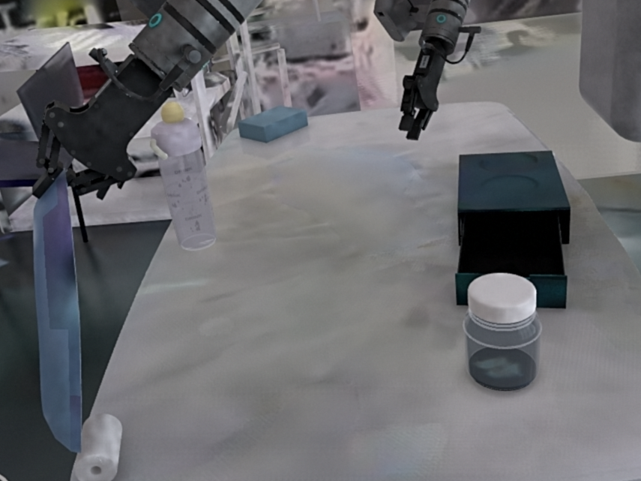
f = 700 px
How far off is pixel column 429, row 88 from whoever took this picture? Tell me briefly.
Roughly 1046 mm from the viewpoint.
Which one is closer to the lens, the small white roll near column 98, row 462 or the blue round plate near column 59, row 281, in this image? Tell me briefly.
The blue round plate, I think.
Looking at this photo, is the clear jar near column 502, row 348 or pixel column 263, row 136 farther from where the picture was taken? Answer in a sentence.
I'd go with pixel column 263, row 136.
What's the camera depth reading for the teal box near column 520, row 238? Tell me briefly.
Around 1004 mm.
